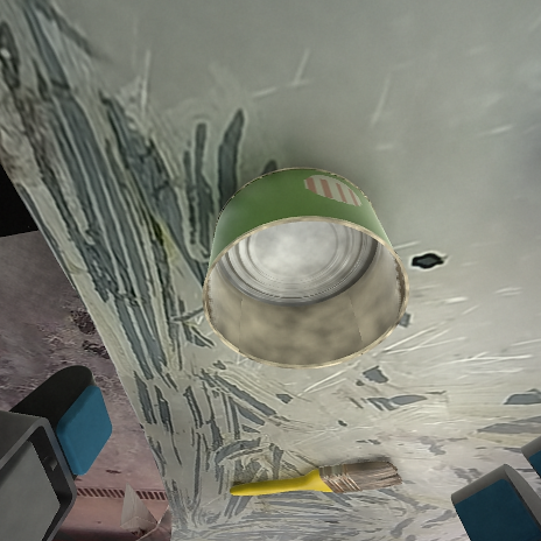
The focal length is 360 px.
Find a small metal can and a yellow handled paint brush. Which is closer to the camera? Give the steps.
Small metal can: pixel (297, 236), depth ≈ 21.9 cm
Yellow handled paint brush: pixel (376, 478), depth ≈ 38.7 cm
Compare the depths: 21.9 < 38.7
Answer: small metal can
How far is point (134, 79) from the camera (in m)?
0.178
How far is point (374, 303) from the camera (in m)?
0.207
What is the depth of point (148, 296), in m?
0.267
